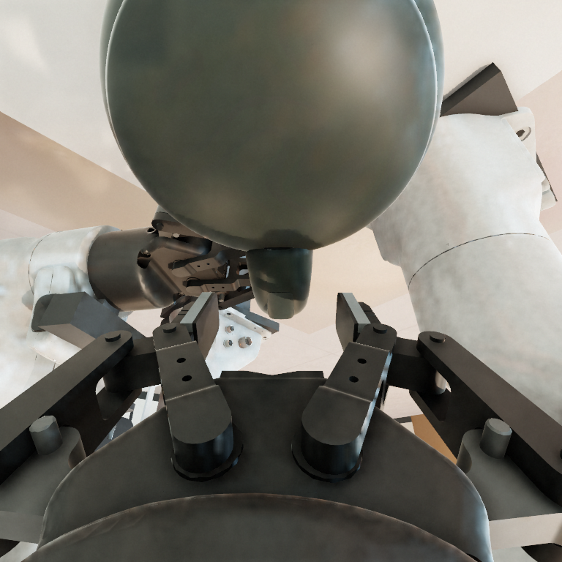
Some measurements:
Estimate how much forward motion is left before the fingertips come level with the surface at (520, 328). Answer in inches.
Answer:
Around 0.6 inches
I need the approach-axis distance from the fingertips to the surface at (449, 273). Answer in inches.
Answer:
Around 2.6 inches
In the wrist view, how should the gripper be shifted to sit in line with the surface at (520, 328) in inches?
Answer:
5.6 inches right, then 0.7 inches down
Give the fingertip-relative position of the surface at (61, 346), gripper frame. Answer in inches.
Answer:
6.3 inches left, then 2.0 inches down, then 1.8 inches forward
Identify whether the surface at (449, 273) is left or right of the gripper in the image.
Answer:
Right
